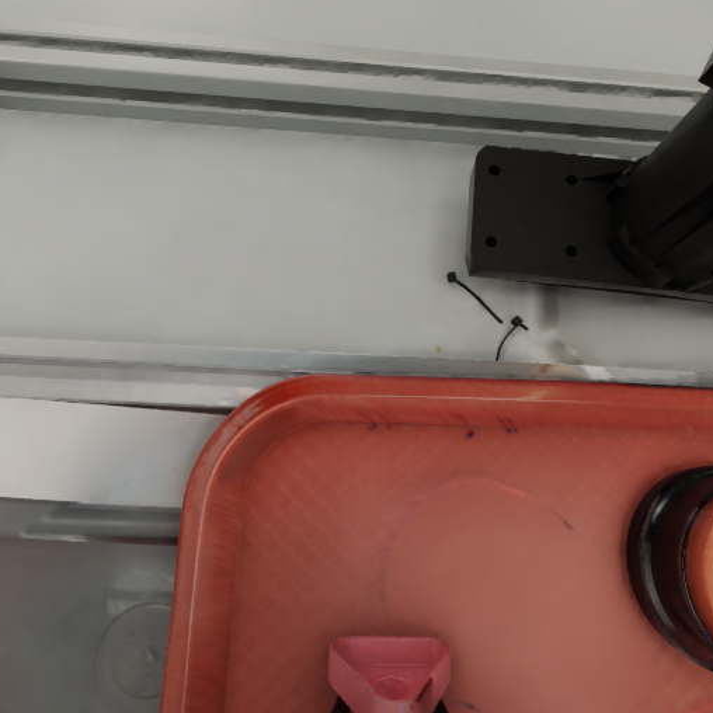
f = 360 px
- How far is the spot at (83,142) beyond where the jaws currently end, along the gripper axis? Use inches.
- 1.5 inches.
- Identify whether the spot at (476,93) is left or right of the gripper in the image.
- Right.
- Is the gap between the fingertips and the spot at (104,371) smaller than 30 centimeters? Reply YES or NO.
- YES.
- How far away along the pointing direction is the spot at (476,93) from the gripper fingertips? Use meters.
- 0.021 meters.
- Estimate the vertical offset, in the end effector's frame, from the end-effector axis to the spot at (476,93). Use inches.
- Up: 11.9 inches.
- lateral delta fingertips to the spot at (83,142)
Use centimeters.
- Left: 18.7 centimeters.
